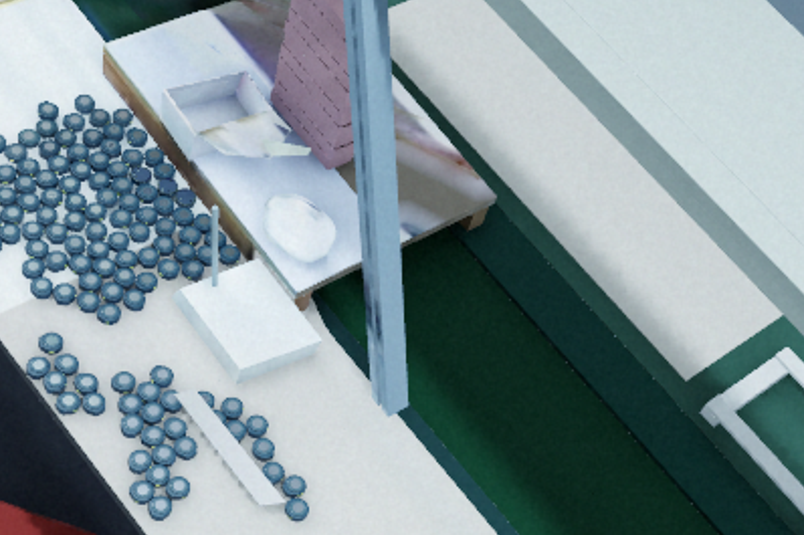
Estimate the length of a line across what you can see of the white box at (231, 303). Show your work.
True size: about 12.9 cm
Opposite edges: (196, 332), (270, 274)
Apparent size = sqrt((270 - 196)^2 + (332 - 274)^2) = 94 px
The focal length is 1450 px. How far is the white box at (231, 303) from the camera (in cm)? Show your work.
Distance from the camera = focal length * true size / apparent size = 1450 * 12.9 / 94 = 199.0 cm
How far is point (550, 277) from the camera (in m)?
2.178
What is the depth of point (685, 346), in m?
2.176
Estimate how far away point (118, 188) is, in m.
2.033
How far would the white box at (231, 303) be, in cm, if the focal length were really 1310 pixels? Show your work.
Distance from the camera = focal length * true size / apparent size = 1310 * 12.9 / 94 = 179.8 cm
